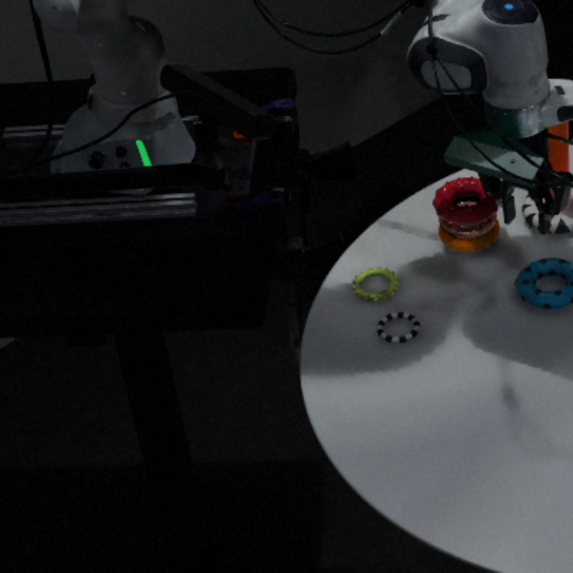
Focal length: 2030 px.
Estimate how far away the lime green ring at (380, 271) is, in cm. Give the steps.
Real size ~ 6.5 cm
Edge pixels: (352, 287), (398, 281)
Size in the image = sqrt((398 - 352)**2 + (287 - 281)**2) = 46 px
Depth = focal length * real size / size in the image = 2030 * 6.5 / 46 = 286.8 cm
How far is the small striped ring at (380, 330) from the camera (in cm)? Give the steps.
Real size ~ 5.9 cm
Edge pixels: (377, 328), (419, 328)
Size in the image = 419 - 377 = 42 px
Depth = focal length * real size / size in the image = 2030 * 5.9 / 42 = 285.2 cm
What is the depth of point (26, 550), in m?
4.09
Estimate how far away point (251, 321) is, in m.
2.90
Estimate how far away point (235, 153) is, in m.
3.15
